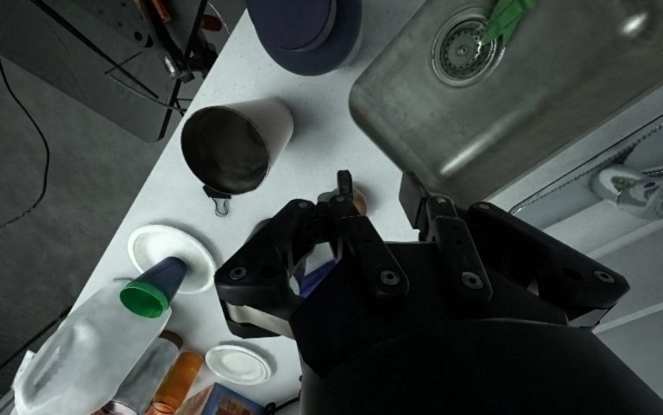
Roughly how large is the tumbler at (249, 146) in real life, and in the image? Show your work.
Physical size ≈ 12.1 cm
Opposite edges: (183, 157), (289, 140)
Apparent size = √((289 − 183)² + (157 − 140)²) = 107 px
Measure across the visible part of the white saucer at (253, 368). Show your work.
Physical size ≈ 17.3 cm
Opposite edges: (206, 354), (270, 375)
Apparent size = √((270 − 206)² + (375 − 354)²) = 67 px
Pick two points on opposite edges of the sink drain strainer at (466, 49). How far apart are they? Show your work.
Physical size ≈ 8.2 cm
Opposite edges: (449, 32), (482, 65)
Apparent size = √((482 − 449)² + (65 − 32)²) = 47 px
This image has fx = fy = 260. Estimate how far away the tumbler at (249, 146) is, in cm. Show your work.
Depth = focal length × physical size / apparent size = 260 × 12.1 / 107 = 29.4 cm
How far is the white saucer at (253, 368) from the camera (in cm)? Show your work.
Depth = focal length × physical size / apparent size = 260 × 17.3 / 67 = 67.1 cm
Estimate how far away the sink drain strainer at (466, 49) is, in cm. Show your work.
Depth = focal length × physical size / apparent size = 260 × 8.2 / 47 = 45.4 cm
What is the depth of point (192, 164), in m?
0.265
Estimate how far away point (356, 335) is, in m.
0.069
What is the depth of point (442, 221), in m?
0.105
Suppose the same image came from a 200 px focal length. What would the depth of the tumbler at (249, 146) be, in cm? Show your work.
Depth = focal length × physical size / apparent size = 200 × 12.1 / 107 = 22.6 cm
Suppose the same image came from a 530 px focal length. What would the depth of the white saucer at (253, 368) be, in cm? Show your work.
Depth = focal length × physical size / apparent size = 530 × 17.3 / 67 = 136.9 cm
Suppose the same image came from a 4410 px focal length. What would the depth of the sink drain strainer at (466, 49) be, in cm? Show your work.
Depth = focal length × physical size / apparent size = 4410 × 8.2 / 47 = 769.4 cm
